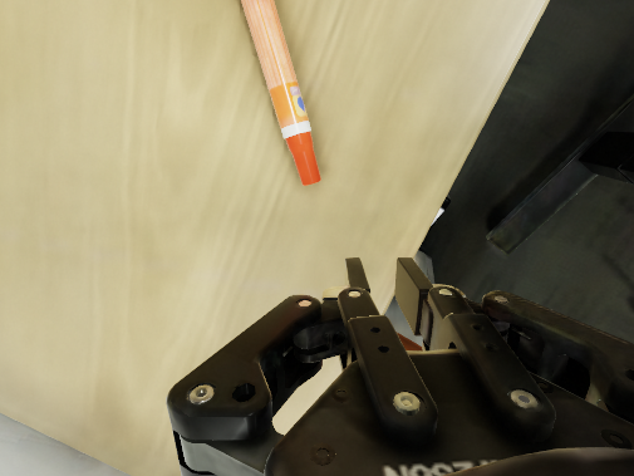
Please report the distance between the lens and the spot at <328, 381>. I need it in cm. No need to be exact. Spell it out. Twenty-five centimetres.
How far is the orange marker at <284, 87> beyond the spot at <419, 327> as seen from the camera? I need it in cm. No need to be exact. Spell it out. Five centimetres.
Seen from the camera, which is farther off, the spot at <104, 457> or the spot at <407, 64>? The spot at <104, 457>.
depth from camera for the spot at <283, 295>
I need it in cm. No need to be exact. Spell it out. Twenty-four centimetres.
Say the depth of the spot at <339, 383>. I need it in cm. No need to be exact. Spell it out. Nine centimetres.
